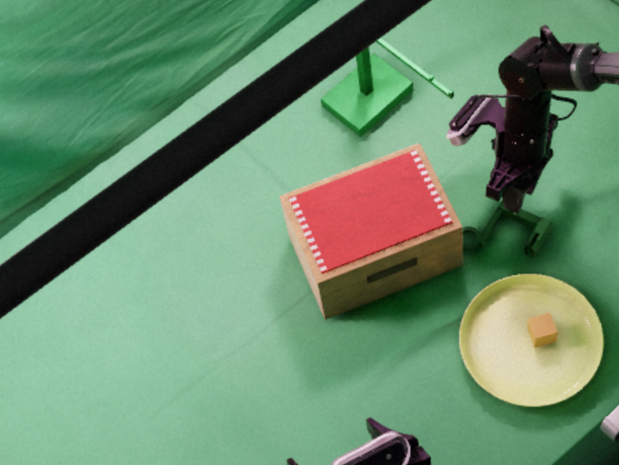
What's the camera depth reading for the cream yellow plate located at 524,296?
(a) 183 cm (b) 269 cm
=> (a)
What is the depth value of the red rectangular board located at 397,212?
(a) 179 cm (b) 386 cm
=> (a)
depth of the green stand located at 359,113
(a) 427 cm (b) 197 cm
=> (b)
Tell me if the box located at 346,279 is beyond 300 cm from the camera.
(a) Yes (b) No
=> (b)
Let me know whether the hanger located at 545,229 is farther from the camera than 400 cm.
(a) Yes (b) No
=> (b)
